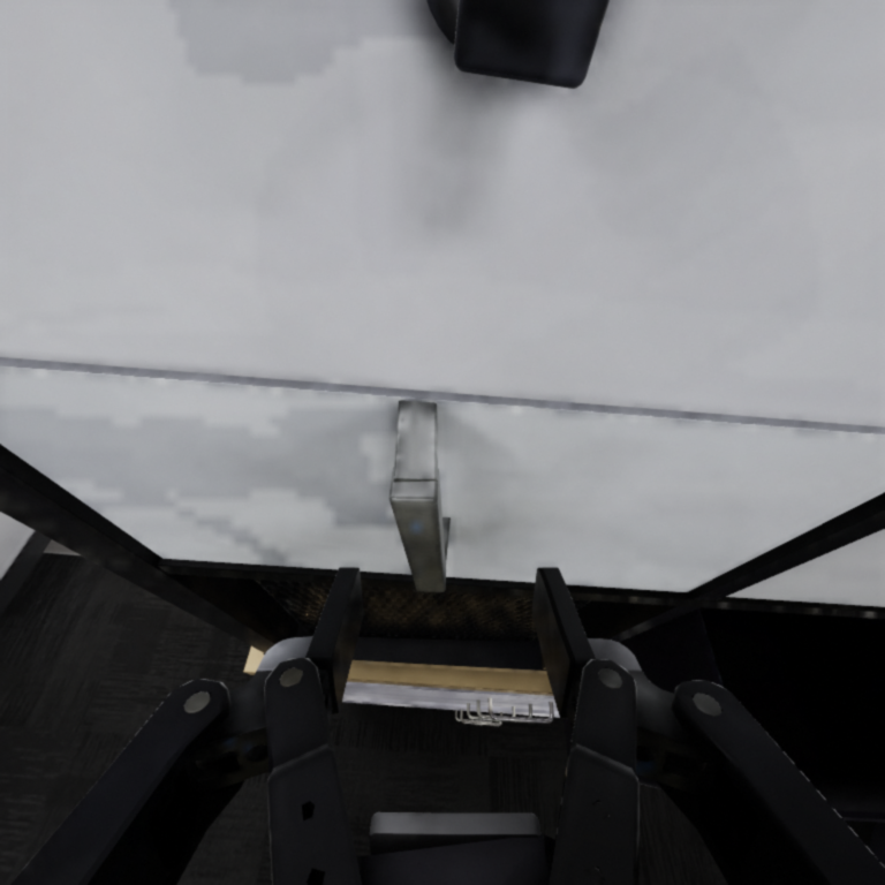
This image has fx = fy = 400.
Query: How far forward, along the gripper's axis, is the surface at 156,520 from the tips of the jaws in mm? Return JSON.
Result: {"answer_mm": 55}
Query: How far should you strafe to line up with the surface at 156,520 in mm? Return JSON. Positive means left.
Result: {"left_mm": 144}
Query: What's the distance between the gripper's fingertips and the surface at 184,504 in mm? Return JSON.
Result: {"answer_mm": 127}
Query: In the gripper frame, how far must I translate up or down so I'm aligned with the surface at 66,479 in mm? Return JSON. Count up as positive.
Result: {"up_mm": 22}
Query: Left or right: which way must the jaws travel to line up with the surface at 66,479? Return JSON.
Result: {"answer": "left"}
Query: if the hand moves 20 mm straight ahead, does it still fall short of the surface at 66,479
Return JSON.
Result: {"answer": true}
